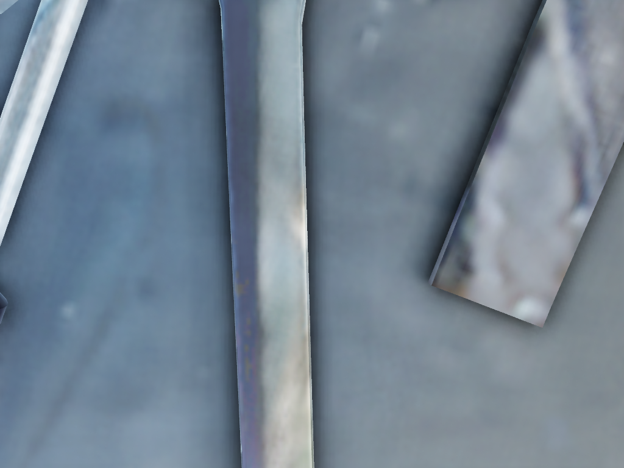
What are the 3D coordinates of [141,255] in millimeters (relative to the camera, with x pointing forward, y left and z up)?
(122, 32, -4)

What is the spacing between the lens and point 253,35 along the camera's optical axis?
11.4cm

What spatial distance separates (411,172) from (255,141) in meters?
0.03

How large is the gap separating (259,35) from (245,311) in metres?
0.05

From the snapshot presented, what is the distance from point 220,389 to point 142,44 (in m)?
0.07

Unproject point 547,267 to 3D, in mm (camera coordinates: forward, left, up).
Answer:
(117, -43, -6)

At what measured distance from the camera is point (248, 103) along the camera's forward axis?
0.12 m

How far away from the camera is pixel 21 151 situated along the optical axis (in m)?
0.11

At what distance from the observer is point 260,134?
11.5 cm

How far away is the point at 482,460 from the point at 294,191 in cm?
6.3

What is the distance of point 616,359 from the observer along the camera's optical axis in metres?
0.12

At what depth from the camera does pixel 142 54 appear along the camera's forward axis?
0.12 metres

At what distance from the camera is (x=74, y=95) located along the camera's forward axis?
4.75 inches

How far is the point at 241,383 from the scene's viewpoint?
116 millimetres
